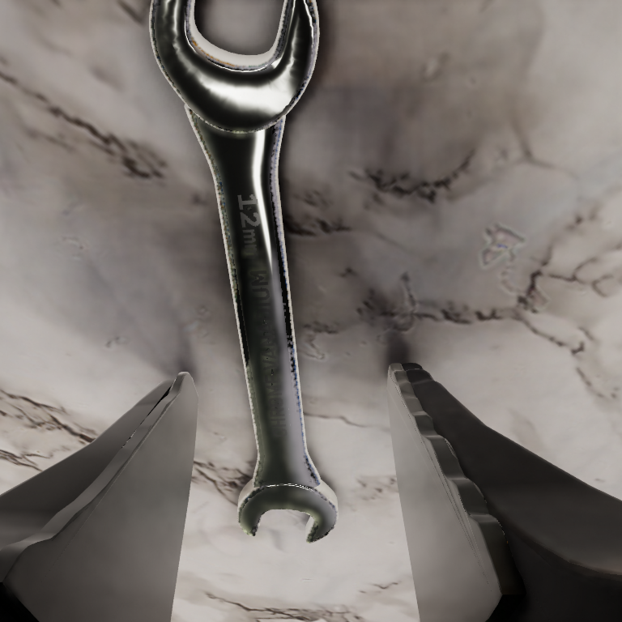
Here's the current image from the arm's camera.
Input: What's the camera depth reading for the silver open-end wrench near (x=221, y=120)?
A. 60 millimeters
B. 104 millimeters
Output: B.
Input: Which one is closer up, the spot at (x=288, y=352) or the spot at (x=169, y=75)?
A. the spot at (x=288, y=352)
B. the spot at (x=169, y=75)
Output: B.
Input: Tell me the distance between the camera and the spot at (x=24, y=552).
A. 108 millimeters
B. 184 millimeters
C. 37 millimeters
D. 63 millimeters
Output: D.
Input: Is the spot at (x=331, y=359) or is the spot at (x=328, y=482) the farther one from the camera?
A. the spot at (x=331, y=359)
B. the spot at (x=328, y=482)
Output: B.
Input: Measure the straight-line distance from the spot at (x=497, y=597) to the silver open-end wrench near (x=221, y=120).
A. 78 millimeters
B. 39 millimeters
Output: A.
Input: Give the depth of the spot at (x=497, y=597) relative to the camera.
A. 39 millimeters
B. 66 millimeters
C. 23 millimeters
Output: B.
